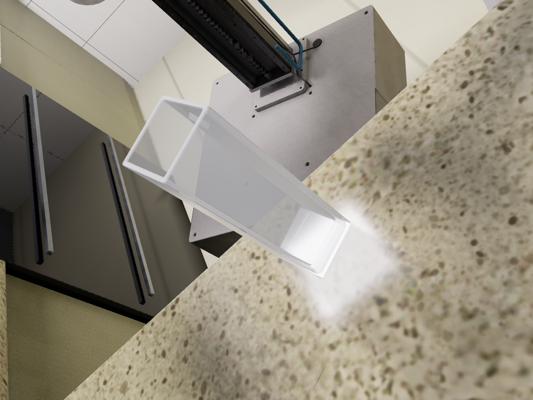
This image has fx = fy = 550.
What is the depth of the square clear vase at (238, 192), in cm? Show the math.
True span ≈ 8.0 cm
Endpoints: (220, 223), (263, 150)
Span in pixels = √((263 - 220)² + (223 - 150)²) = 85 px
Distance from the camera = focal length · true span / span in pixels = 550 · 8.0 / 85 = 51.8 cm
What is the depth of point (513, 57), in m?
0.57
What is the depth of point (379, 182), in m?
0.61
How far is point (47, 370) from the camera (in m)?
1.08
